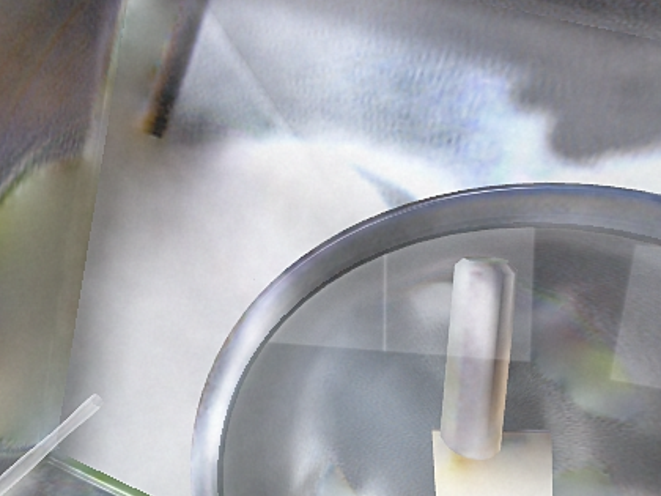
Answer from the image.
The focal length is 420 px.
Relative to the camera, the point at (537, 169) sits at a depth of 25 centimeters.
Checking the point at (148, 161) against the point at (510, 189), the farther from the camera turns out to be the point at (148, 161).
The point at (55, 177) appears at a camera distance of 24 centimeters.
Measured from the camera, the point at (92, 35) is 24 centimeters away.
